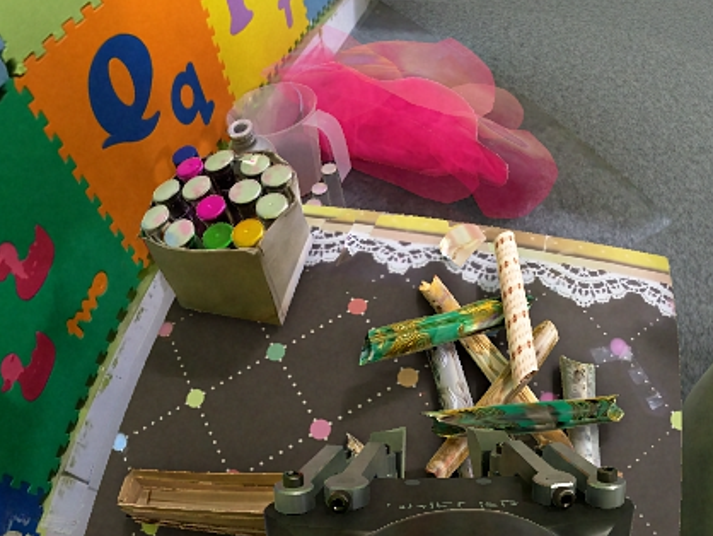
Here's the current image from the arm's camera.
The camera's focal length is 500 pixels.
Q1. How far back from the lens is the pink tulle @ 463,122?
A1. 67.8 centimeters

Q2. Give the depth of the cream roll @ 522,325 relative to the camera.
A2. 28.8 centimeters

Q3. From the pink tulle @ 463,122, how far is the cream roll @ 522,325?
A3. 46.2 centimeters

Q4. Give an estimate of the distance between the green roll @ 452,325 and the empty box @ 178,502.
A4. 20.5 centimeters

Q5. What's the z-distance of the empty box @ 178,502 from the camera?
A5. 27.0 centimeters

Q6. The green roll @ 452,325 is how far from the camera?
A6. 30.6 centimeters

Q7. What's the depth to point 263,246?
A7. 30.5 centimeters

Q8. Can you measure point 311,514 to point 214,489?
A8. 19.4 centimeters

